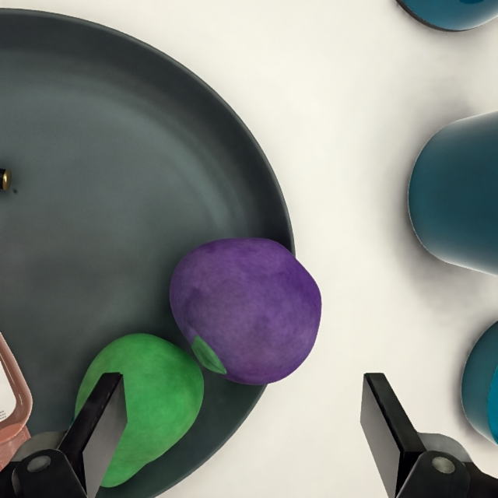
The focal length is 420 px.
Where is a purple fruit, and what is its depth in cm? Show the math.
Location: (266, 333)
Edge pixels: (209, 241), (289, 374)
Apparent size = √((289 - 209)² + (374 - 241)²) = 155 px
Physical size ≈ 7.4 cm
Distance = focal length · physical size / apparent size = 420 · 7.4 / 155 = 20.1 cm
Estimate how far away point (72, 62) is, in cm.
21.1
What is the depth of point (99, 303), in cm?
23.7
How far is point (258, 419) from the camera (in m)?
0.286
